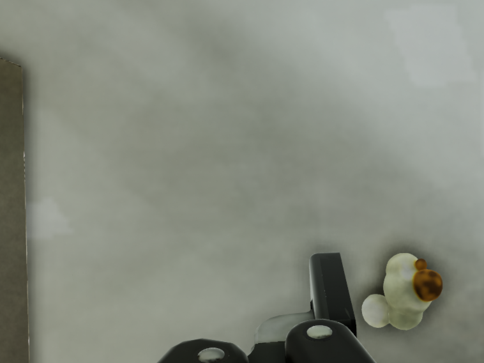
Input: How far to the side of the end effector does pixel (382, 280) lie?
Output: left 0.7 centimetres
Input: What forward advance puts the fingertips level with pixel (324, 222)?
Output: around 1.4 centimetres
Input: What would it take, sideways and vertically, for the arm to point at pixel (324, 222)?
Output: left 2.2 centimetres, up 1.1 centimetres
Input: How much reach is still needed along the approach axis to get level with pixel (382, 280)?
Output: around 1.4 centimetres
